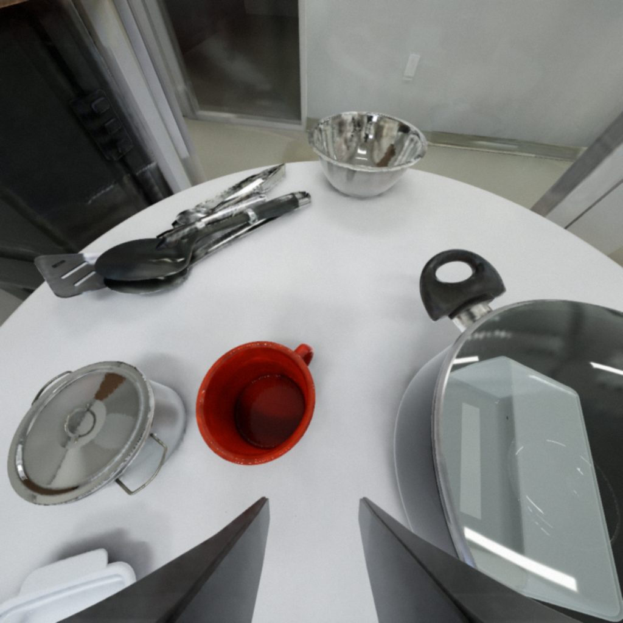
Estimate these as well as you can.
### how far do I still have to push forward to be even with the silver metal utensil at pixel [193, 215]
About 0.343 meters

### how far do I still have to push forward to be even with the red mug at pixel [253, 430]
About 0.131 meters

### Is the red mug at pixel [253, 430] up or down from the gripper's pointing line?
Down

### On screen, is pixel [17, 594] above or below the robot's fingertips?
Below

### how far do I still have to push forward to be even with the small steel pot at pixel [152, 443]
About 0.089 meters

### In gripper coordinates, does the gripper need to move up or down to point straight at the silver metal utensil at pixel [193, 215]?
Up

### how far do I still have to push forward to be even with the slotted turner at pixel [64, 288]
About 0.203 meters

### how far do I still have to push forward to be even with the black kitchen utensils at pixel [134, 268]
About 0.251 meters

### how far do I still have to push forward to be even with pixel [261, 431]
About 0.131 meters

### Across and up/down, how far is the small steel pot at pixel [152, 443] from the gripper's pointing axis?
0.133 meters to the left, 0.057 meters down

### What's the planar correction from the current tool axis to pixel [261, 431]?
0.052 meters to the left, 0.084 meters down

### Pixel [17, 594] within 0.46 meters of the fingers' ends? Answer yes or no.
Yes

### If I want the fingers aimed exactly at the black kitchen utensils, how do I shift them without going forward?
0.240 meters to the left, 0.072 meters up

